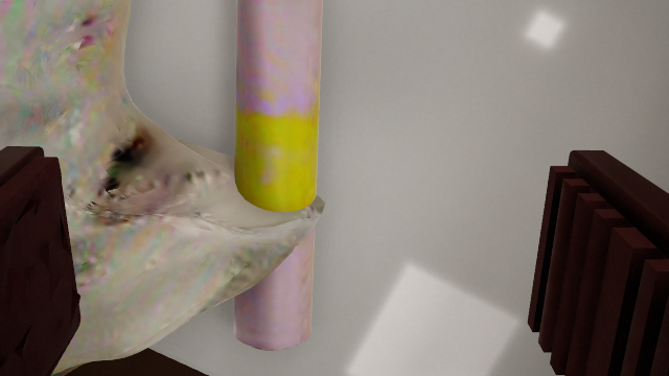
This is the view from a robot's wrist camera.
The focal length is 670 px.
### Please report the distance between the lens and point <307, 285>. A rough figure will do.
Around 26 centimeters

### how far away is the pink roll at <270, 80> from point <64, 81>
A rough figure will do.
Around 7 centimeters

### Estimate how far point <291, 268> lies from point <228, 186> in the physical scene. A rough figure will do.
Around 4 centimeters

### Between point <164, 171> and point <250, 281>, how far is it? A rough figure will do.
Around 5 centimeters

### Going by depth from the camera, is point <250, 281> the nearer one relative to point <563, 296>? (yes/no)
No

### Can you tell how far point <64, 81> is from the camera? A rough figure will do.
Around 22 centimeters

